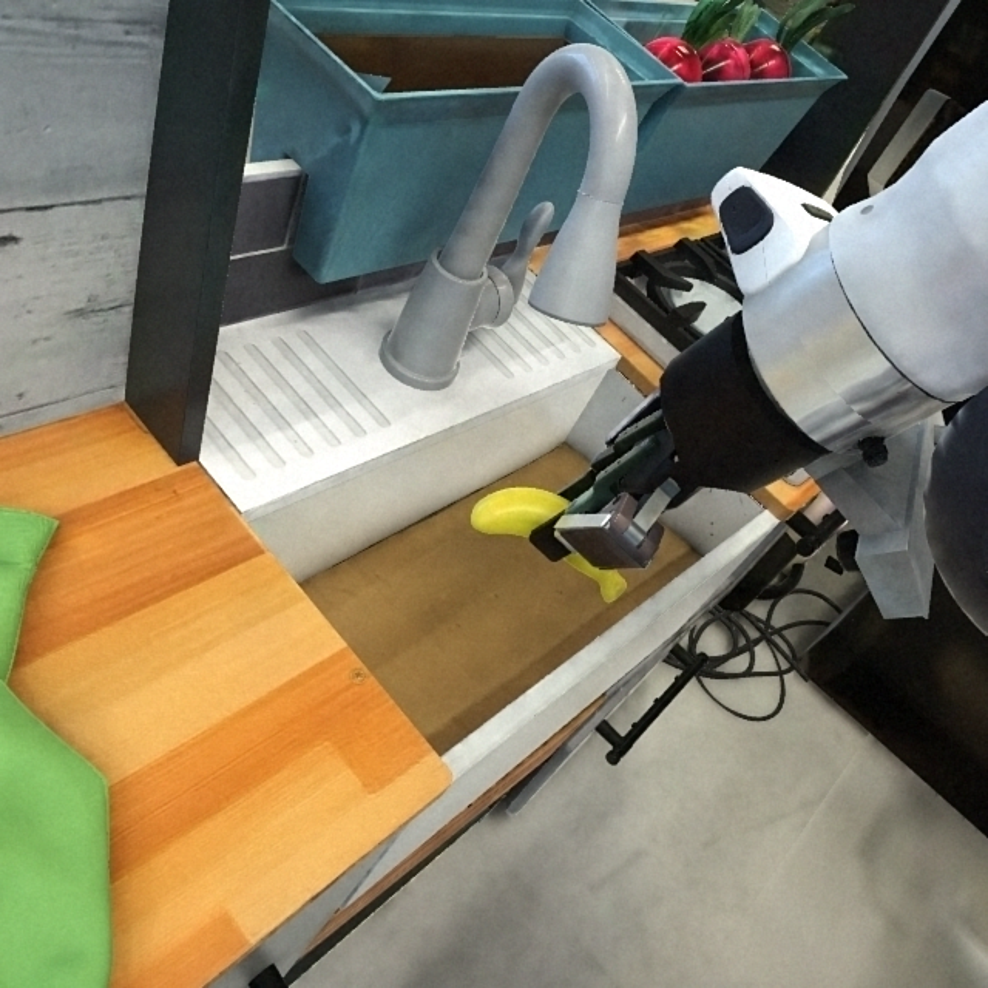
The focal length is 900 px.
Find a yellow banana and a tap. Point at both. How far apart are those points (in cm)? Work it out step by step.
Yellow banana: at (519, 502), depth ≈ 49.9 cm
Tap: at (571, 263), depth ≈ 39.2 cm
Gap in the image plane ≈ 10.7 cm
Depth gap = 49.9 − 39.2 = 10.7 cm
Straight-line distance = √(gap in the image plane² + depth gap²) = √(10.7² + 10.7²) = 15.1 cm
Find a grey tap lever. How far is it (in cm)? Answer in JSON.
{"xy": [514, 267], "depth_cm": 54.2}
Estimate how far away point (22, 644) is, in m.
0.35
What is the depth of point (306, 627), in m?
0.40
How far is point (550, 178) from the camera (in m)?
0.57
